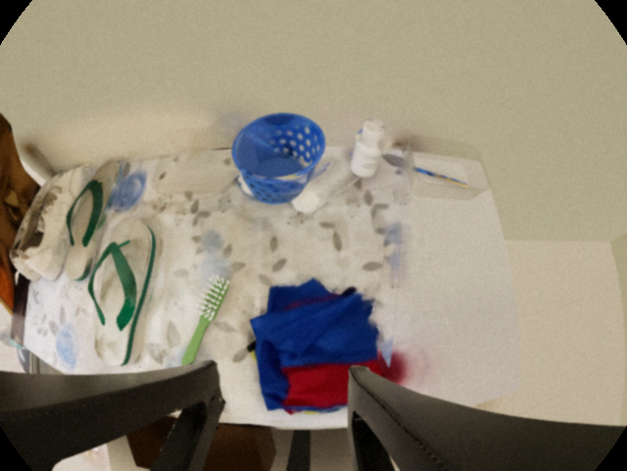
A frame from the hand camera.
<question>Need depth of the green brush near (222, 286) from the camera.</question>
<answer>Around 34.2 centimetres</answer>
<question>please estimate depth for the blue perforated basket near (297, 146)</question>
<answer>Around 41.2 centimetres</answer>
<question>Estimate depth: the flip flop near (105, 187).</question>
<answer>Around 40.4 centimetres</answer>
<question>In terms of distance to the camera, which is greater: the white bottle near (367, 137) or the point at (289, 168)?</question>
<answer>The point at (289, 168)</answer>
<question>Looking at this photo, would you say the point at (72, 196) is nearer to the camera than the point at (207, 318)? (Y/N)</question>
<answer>N</answer>
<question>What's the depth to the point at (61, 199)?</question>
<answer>Around 34.6 centimetres</answer>
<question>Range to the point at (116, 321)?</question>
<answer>Around 30.3 centimetres</answer>
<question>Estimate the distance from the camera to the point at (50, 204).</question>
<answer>Around 32.4 centimetres</answer>
